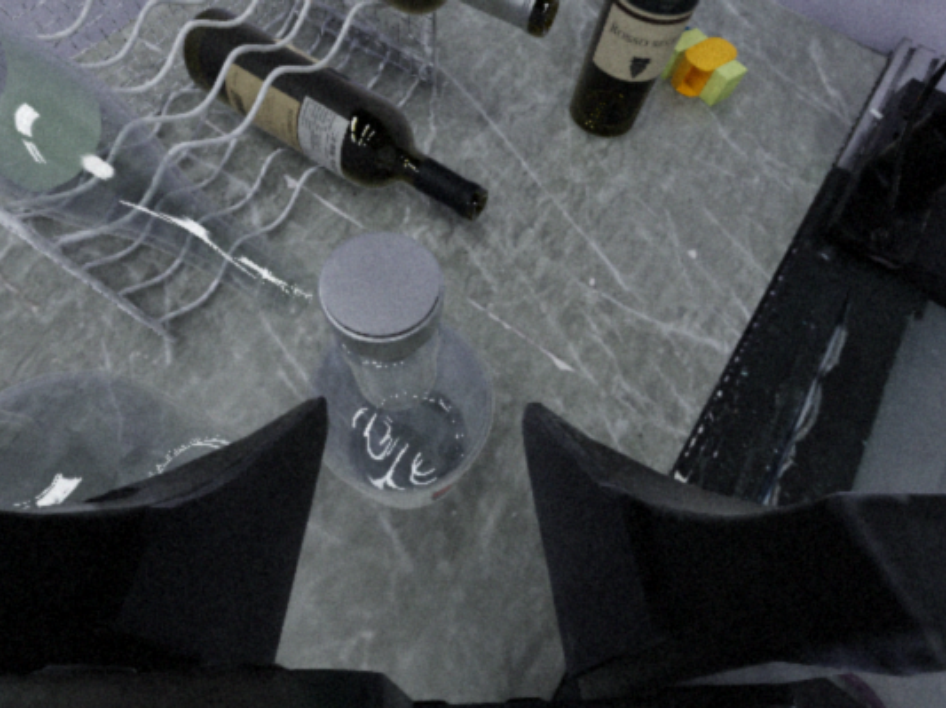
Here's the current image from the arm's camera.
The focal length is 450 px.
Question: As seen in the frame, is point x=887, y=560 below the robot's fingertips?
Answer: yes

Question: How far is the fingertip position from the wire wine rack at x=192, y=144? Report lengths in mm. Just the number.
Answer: 256

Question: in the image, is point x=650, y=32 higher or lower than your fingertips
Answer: higher

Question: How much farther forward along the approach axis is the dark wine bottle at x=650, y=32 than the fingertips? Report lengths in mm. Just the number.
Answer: 352

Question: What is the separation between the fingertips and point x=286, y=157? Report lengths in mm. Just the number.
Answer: 388

